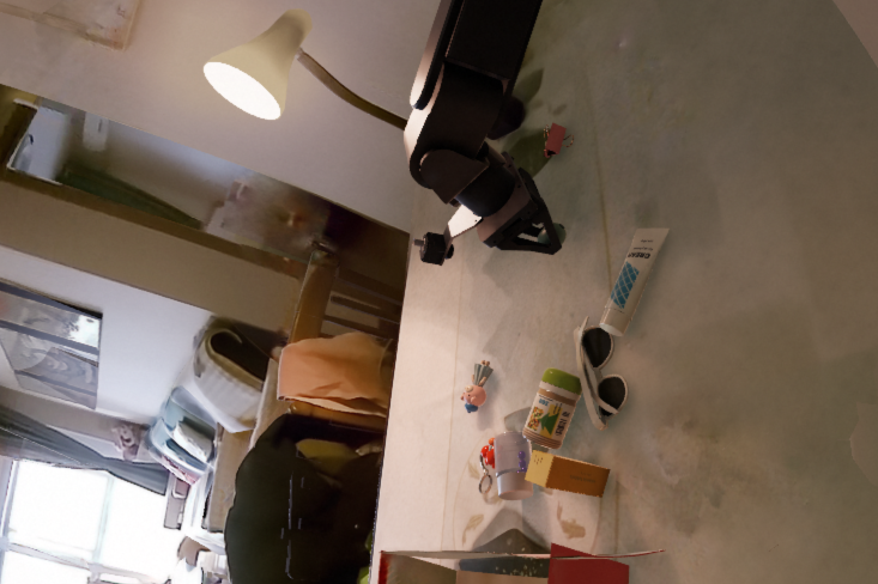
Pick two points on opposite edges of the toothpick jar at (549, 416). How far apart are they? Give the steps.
True span ~ 6.1 cm
Endpoints: (539, 445), (561, 387)
Span in the image = sqrt((561 - 539)**2 + (445 - 387)**2) = 62 px
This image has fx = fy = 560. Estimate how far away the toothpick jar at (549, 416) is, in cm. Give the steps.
Depth = focal length * true span / span in the image = 560 * 6.1 / 62 = 55.1 cm
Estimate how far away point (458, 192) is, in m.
0.496
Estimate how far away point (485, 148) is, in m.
0.492
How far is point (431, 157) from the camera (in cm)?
46.3
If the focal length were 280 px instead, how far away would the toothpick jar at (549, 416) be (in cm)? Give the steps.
Depth = focal length * true span / span in the image = 280 * 6.1 / 62 = 27.5 cm
